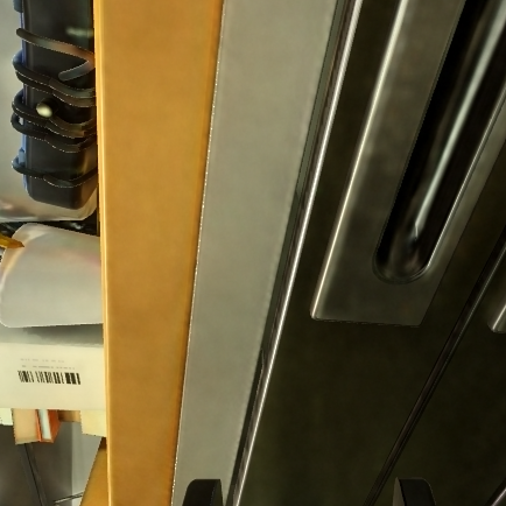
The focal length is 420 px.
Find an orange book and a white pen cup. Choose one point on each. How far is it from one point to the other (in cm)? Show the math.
Orange book: at (47, 417), depth: about 52.8 cm
White pen cup: at (36, 289), depth: about 28.5 cm
Offset across the image: about 24.9 cm
Depth offset = 52.8 - 28.5 = 24.3 cm
Straight-line distance = sqrt(offset across the image^2 + depth offset^2) = sqrt(24.9^2 + 24.3^2) = 34.8 cm
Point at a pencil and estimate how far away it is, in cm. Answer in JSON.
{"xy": [7, 240], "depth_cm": 28.4}
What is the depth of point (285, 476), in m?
0.248
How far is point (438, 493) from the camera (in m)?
0.284
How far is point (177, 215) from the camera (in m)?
0.159
